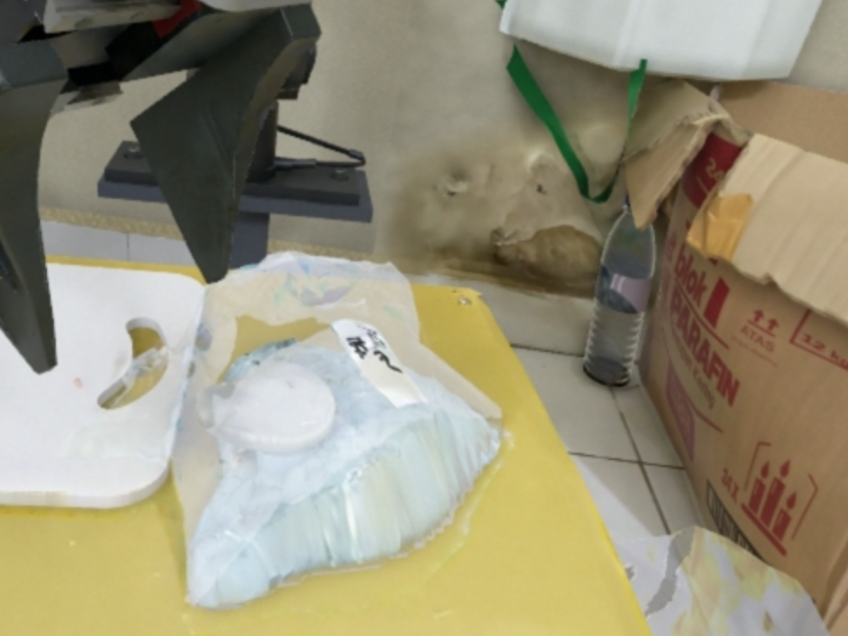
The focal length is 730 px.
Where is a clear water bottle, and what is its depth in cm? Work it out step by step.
Location: (620, 331)
Opposite edges: (595, 291), (647, 302)
Span in pixels = sqrt((647 - 595)^2 + (302 - 291)^2) = 53 px
Real span ≈ 5.8 cm
Depth = focal length * real span / span in pixels = 730 * 5.8 / 53 = 79.9 cm
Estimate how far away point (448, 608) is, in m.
0.301
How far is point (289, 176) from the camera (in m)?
0.632
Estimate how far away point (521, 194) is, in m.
0.845
